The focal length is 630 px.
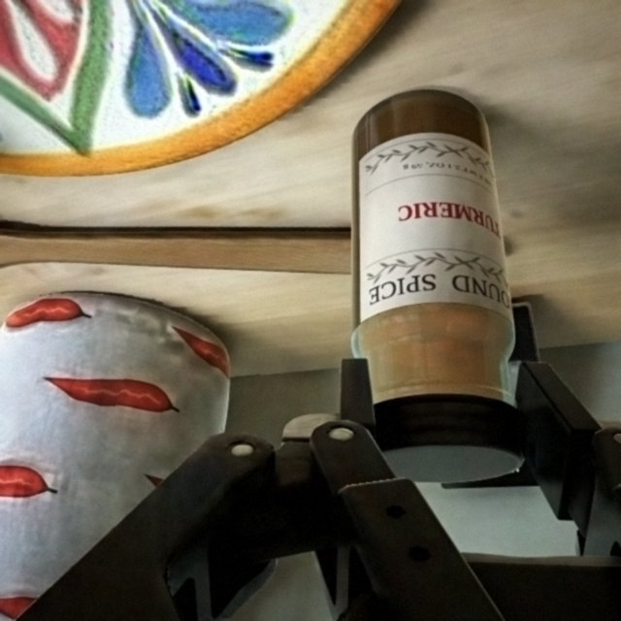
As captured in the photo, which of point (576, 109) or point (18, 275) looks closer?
point (576, 109)

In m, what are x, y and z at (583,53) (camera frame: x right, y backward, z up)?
(0.079, -0.183, 0.074)

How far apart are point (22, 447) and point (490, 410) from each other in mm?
227

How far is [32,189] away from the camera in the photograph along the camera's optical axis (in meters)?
0.258

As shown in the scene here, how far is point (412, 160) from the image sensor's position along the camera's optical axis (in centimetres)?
18.2

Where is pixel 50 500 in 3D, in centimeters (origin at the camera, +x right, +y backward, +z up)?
(-11.5, -27.9, -8.4)

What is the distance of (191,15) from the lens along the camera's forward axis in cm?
16.5

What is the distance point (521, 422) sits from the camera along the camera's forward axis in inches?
6.20

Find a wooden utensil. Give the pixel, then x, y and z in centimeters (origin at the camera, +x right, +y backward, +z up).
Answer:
(128, 246), at (-7.8, -27.2, 2.7)

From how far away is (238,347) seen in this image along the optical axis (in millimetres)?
385

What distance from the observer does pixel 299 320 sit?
0.347 metres

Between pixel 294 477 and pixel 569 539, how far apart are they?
25.3 centimetres

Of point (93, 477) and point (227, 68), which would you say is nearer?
point (227, 68)

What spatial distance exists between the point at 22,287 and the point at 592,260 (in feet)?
0.926

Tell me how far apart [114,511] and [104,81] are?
0.622ft

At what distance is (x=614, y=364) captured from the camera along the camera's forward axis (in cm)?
34.5

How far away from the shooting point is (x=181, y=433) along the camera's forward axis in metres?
0.321

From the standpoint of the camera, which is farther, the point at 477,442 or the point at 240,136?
the point at 240,136
